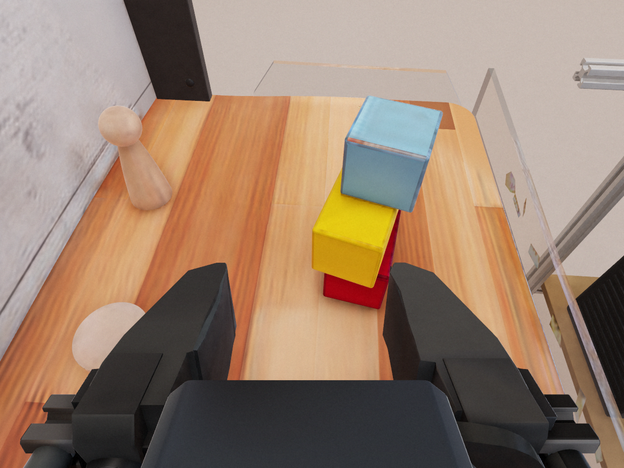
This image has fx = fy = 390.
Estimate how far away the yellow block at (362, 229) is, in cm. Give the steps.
True size ≈ 2.8 cm
Edges: (318, 215), (388, 238)
Size in the image = √((388 − 318)² + (238 − 215)²) = 74 px
Distance from the camera = focal length × true size ÷ size in the image = 390 × 2.8 ÷ 74 = 14.8 cm
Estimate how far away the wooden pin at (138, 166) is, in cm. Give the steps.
True size ≈ 6.2 cm
Edges: (111, 106), (157, 208)
Size in the image = √((157 − 111)² + (208 − 106)²) = 112 px
Distance from the camera = focal length × true size ÷ size in the image = 390 × 6.2 ÷ 112 = 21.6 cm
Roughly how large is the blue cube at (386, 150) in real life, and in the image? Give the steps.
True size ≈ 4.0 cm
Edges: (372, 202), (400, 101)
Size in the image = √((400 − 372)² + (202 − 101)²) = 105 px
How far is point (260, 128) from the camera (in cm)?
28.0
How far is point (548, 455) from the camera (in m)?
0.069
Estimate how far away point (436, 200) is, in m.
0.239
